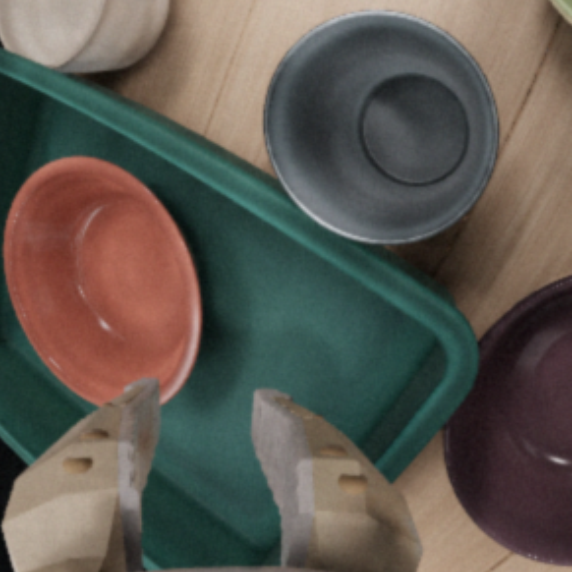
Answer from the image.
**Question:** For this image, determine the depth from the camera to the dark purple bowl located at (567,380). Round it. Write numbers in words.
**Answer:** twenty-four centimetres

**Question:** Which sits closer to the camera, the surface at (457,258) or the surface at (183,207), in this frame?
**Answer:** the surface at (457,258)

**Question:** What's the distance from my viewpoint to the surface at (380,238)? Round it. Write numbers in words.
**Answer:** seventeen centimetres

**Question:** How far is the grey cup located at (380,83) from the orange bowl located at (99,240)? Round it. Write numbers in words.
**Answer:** twenty-one centimetres

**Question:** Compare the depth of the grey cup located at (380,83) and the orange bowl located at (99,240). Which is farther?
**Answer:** the orange bowl

